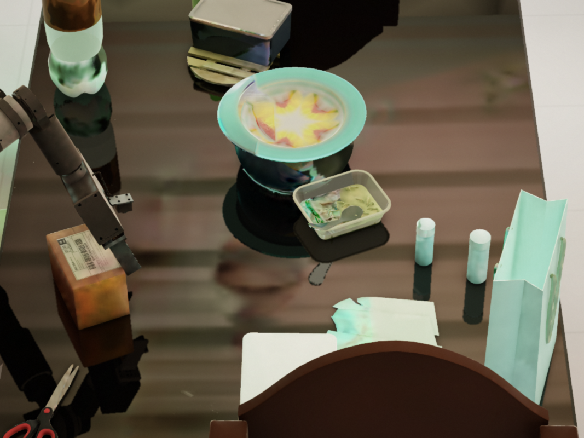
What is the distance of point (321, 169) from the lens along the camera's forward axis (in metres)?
2.71

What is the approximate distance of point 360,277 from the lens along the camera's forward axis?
8.542 ft

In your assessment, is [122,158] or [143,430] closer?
[143,430]

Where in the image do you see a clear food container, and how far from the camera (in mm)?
(327, 186), 2729 mm

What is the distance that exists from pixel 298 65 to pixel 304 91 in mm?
221

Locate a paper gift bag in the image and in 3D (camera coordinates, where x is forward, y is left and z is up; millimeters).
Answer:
(541, 236), at (2359, -363, -26)

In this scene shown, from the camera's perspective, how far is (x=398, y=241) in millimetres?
2665

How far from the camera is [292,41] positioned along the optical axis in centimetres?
307.7

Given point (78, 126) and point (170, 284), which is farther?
point (78, 126)

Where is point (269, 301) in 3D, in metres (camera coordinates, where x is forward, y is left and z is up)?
(2.565, 0.037, -0.132)

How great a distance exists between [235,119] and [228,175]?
11.2 cm

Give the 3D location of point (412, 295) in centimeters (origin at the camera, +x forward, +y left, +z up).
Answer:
(257.2, -19.2, -12.2)

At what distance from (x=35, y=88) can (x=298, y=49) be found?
497mm

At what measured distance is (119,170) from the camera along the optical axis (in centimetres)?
280.5

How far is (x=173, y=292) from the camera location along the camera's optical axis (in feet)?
8.47

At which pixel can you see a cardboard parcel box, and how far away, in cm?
(86,261), 250.8 cm

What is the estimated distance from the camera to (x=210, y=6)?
3020 millimetres

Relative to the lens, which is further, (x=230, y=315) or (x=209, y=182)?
(x=209, y=182)

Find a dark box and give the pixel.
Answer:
[215, 44]

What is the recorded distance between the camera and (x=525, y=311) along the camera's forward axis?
222.7 cm

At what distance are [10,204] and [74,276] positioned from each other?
1.041 ft
